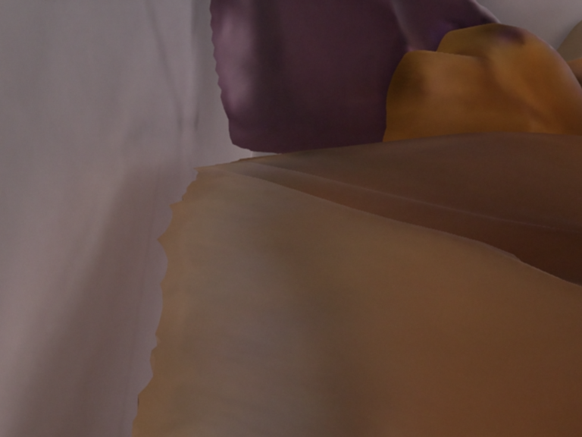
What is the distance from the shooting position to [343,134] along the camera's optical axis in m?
0.282

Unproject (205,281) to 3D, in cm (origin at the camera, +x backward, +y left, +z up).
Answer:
(-16.9, 1.5, -1.1)

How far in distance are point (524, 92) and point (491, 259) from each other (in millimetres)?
138

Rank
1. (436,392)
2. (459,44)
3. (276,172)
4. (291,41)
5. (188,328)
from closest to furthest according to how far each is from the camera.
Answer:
(436,392)
(188,328)
(276,172)
(291,41)
(459,44)

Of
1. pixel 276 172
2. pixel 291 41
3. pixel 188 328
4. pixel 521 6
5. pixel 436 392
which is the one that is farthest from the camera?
pixel 521 6

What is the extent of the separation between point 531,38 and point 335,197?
4.71 inches

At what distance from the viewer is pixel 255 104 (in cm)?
28.2

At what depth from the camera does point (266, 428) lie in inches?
5.23

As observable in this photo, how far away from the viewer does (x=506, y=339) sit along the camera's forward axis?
0.470ft

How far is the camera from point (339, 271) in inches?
6.43

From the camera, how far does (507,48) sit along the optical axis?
0.292 m

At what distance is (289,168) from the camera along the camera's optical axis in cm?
25.7

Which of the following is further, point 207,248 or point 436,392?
point 207,248

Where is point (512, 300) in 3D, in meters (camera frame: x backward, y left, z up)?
(-0.149, -0.035, -0.013)

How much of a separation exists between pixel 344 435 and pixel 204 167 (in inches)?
4.76

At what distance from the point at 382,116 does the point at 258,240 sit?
117 mm

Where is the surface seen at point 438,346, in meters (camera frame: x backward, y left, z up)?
(-0.145, -0.023, -0.020)

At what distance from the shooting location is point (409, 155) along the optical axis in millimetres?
248

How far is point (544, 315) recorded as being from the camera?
145 mm

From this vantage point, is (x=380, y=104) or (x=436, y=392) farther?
(x=380, y=104)

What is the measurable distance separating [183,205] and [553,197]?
87 millimetres

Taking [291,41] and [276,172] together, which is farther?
[291,41]
